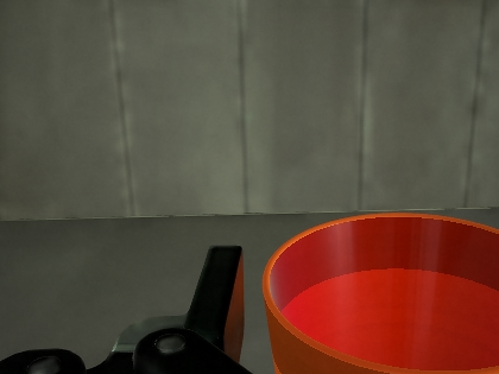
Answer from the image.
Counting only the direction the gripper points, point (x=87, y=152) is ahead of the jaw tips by 22 cm.
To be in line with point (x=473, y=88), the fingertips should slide 6 cm right.
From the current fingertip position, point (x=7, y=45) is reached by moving 18 cm left, 2 cm up and 21 cm forward.
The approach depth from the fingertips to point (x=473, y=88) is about 23 cm.
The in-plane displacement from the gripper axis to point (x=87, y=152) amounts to 15 cm left and 4 cm down.
